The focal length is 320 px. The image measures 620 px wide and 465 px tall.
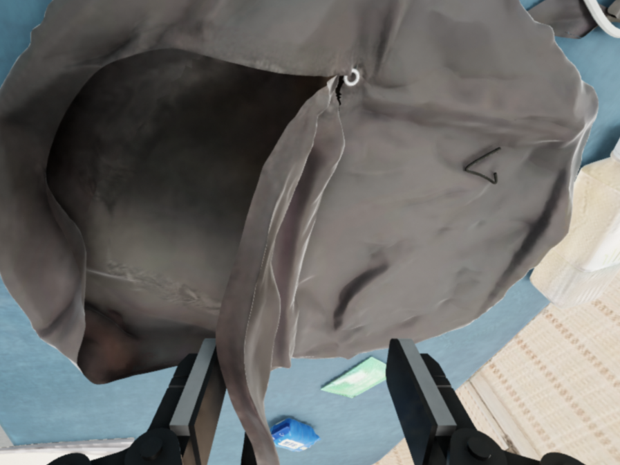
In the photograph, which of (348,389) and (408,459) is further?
(408,459)

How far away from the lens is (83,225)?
0.687 feet

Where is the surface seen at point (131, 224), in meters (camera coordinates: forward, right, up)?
(0.226, -0.130, 0.005)

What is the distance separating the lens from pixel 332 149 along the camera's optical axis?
0.20 metres

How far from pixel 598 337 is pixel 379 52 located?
60.1 centimetres

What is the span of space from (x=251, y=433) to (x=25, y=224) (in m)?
0.16

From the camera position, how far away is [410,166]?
0.807 ft

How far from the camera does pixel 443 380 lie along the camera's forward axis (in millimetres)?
103

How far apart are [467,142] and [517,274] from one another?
156 millimetres

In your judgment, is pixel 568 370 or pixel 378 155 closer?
pixel 378 155

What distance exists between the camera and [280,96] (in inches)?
7.98

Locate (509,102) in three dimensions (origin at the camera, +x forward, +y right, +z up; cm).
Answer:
(22.3, 13.2, 8.6)

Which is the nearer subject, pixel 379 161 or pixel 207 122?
pixel 207 122

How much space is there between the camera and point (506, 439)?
54.8 centimetres

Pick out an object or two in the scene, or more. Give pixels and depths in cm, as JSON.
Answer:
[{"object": "blue tissue pack", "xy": [294, 436], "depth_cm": 50.0}, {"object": "green flat packet", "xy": [348, 386], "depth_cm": 47.5}]

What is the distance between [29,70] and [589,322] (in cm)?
73.7

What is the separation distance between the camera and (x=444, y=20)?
0.18m

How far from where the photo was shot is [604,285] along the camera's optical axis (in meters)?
0.37
